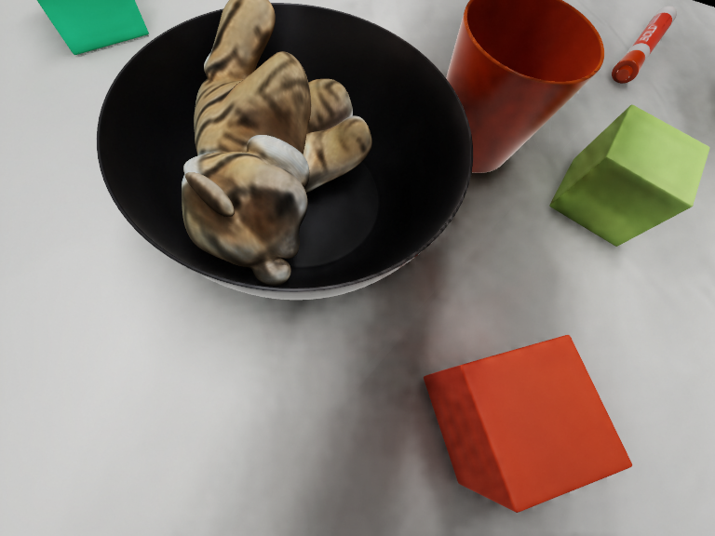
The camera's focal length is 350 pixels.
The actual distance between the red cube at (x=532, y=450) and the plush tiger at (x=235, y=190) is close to 0.157m.
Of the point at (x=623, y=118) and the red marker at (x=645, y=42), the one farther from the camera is the red marker at (x=645, y=42).
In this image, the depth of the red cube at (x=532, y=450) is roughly 0.131m.
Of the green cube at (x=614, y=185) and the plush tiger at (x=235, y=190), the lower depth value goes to the plush tiger.
